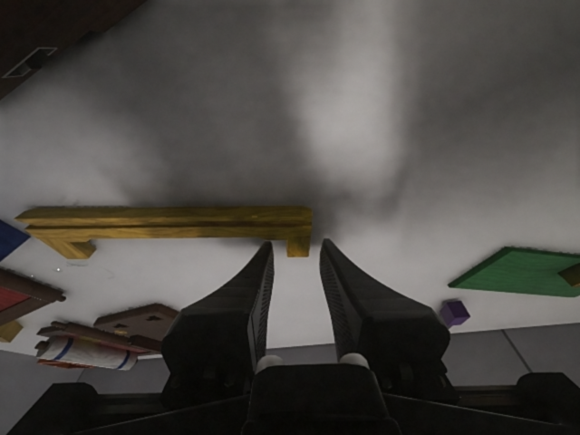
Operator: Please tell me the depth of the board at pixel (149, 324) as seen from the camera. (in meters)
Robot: 0.224 m.
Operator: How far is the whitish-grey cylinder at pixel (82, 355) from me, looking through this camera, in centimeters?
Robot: 26.5 cm.
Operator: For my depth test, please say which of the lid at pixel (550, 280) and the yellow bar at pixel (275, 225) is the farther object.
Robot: The lid.
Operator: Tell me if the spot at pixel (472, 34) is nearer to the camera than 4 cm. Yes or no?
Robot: No.
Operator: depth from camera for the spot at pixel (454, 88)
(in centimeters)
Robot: 7.3 cm.
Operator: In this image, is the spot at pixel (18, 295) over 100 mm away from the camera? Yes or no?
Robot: Yes.
